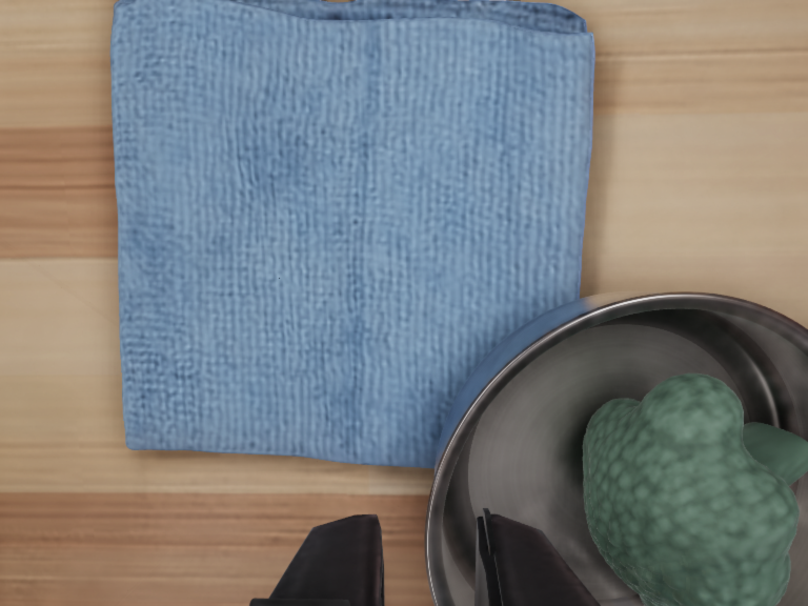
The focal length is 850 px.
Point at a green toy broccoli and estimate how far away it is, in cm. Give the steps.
Position in the image: (711, 482)
Edges: (584, 489), (791, 489)
Span in the image = 791 - 584 = 207 px
Real span ≈ 4.1 cm
Distance = focal length × real span / span in the image = 850 × 4.1 / 207 = 16.8 cm
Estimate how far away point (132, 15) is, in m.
0.184
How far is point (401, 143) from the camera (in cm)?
18.6
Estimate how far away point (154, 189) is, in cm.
19.1
